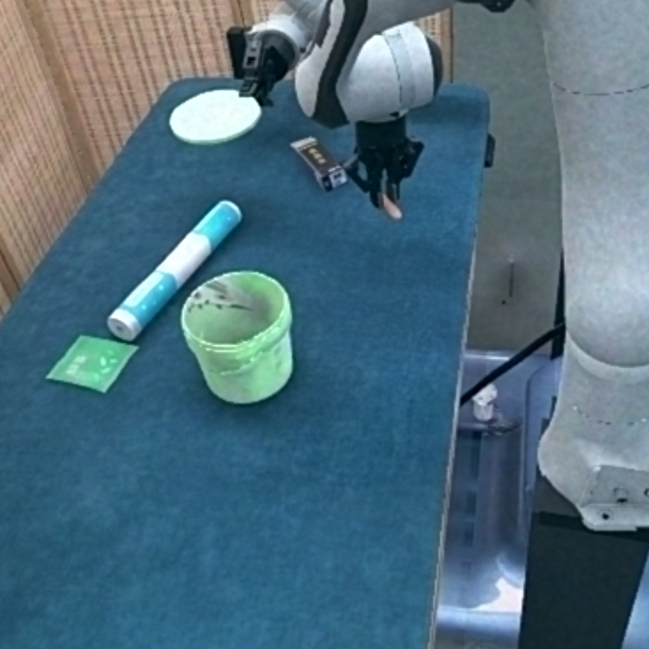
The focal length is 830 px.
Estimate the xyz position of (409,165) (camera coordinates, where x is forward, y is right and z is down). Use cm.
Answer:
(121.6, 12.6, -23.8)

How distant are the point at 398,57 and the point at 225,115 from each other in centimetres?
43.2

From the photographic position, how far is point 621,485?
90.3cm

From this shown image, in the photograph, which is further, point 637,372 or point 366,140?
point 366,140

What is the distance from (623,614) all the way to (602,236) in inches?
25.00

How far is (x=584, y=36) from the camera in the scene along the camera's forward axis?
578 mm

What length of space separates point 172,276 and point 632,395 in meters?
0.731

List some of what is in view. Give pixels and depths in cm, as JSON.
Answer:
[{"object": "green flat packet", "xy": [85, 354], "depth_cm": 123.3}, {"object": "light green bucket", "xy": [248, 297], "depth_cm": 116.9}]

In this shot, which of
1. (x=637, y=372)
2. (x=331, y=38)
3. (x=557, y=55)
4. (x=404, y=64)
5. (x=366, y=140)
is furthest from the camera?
(x=366, y=140)

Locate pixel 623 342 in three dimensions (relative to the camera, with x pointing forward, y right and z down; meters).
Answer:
(0.666, 0.246, 0.015)

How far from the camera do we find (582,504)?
0.931m

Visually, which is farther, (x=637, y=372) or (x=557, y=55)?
(x=637, y=372)

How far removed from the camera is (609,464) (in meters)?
0.880

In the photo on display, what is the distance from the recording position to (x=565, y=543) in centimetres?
100.4

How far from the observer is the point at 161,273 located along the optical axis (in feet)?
4.205

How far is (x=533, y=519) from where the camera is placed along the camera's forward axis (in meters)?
0.985

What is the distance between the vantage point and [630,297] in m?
0.652

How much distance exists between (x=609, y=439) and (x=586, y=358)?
0.110 m
